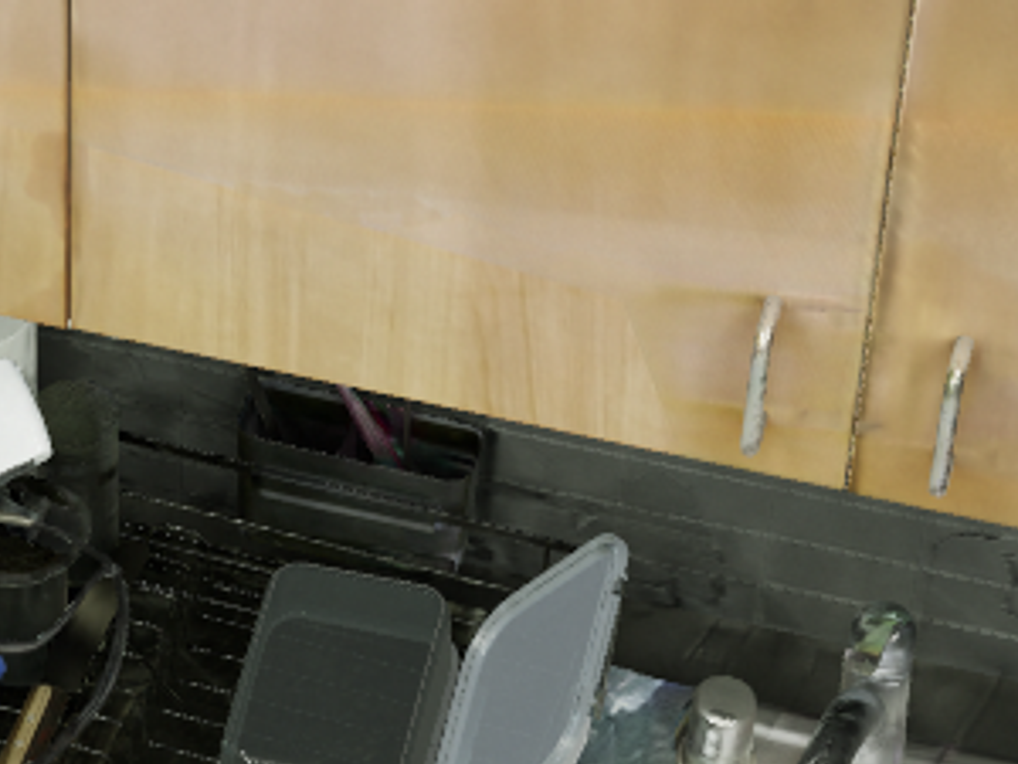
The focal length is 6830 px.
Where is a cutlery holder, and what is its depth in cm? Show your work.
Pixel: (354, 517)
Endpoints: (237, 442), (474, 502)
Size in pixels = sqrt((474 - 237)^2 + (502 - 442)^2) = 244 px
Real size: about 15.5 cm
Distance from the camera = focal length * real size / size in pixels = 6830 * 15.5 / 244 = 433.9 cm
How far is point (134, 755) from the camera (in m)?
4.335
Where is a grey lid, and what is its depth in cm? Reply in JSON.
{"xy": [548, 677], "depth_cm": 423.4}
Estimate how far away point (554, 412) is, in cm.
386.3
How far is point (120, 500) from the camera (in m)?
4.485
